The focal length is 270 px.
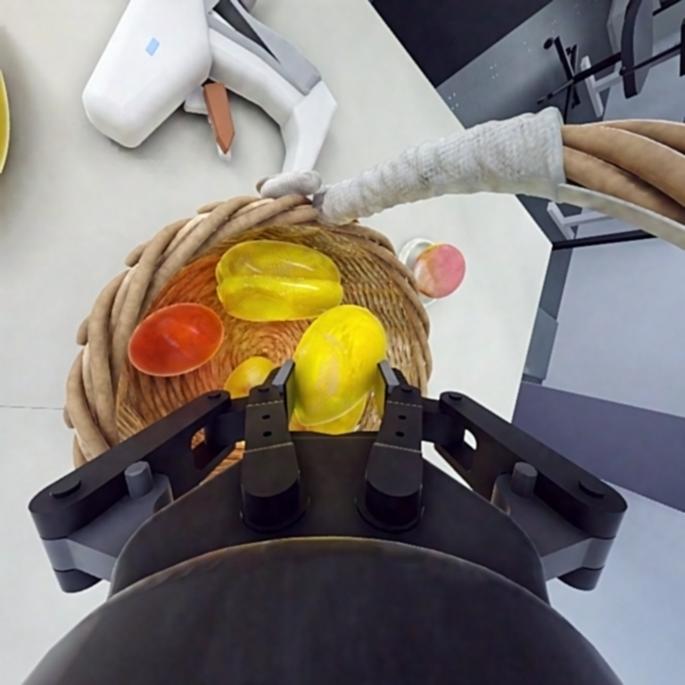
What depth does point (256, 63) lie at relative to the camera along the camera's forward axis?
17.8 centimetres

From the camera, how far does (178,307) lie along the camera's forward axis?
6.20 inches

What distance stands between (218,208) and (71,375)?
8.2cm

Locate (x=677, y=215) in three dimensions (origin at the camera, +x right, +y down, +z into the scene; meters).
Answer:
(0.057, -0.022, 0.045)

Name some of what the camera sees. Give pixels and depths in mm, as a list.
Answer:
- pink peach (440, 277): 282 mm
- yellow fruit (284, 282): 169 mm
- red tomato (155, 346): 145 mm

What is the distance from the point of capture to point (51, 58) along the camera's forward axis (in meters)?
0.145

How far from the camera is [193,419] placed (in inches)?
3.53

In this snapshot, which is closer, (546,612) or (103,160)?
(546,612)

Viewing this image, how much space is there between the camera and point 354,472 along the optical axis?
0.227ft

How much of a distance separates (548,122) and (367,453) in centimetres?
8.7

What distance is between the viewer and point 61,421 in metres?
0.166

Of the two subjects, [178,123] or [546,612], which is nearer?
[546,612]

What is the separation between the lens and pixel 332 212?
12.7 cm

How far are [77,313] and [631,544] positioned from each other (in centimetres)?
71.4

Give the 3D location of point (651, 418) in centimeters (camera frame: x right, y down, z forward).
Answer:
(116.0, 28.6, 100.4)

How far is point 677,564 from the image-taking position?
0.365 metres

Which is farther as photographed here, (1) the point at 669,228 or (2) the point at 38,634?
(2) the point at 38,634

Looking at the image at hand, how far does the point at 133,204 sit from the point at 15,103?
0.200 ft
